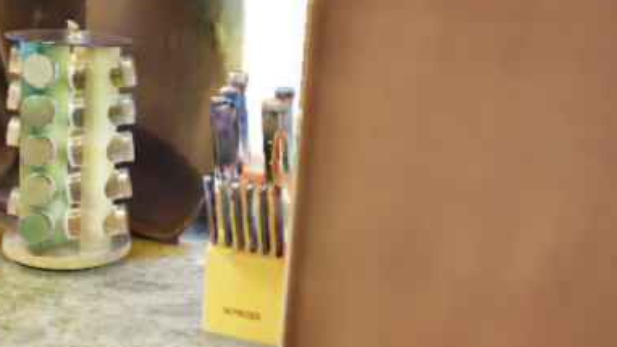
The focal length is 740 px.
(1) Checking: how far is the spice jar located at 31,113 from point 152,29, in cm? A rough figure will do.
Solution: 34 cm.
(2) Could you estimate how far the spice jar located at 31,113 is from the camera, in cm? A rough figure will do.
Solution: 100 cm.
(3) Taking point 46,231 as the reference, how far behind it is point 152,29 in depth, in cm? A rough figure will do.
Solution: 23 cm.
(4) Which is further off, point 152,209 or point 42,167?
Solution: Point 152,209.
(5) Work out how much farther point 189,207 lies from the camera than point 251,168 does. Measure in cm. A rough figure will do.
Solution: 33 cm.
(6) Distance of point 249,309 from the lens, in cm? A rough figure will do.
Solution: 91 cm.
